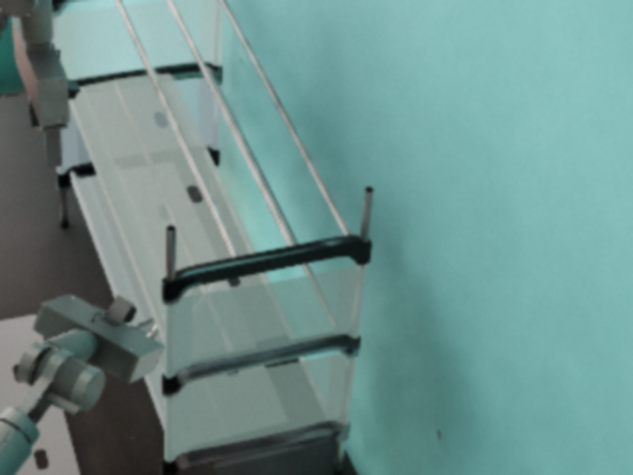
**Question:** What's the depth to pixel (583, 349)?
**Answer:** Around 1.60 m.

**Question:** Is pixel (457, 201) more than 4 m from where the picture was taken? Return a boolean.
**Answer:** False

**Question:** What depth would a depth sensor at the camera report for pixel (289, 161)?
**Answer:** Around 2.44 m.

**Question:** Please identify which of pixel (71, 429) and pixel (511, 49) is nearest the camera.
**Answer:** Pixel (511, 49).

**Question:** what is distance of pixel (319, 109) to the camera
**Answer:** Around 2.25 m.

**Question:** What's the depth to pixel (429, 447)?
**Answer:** Around 2.09 m.

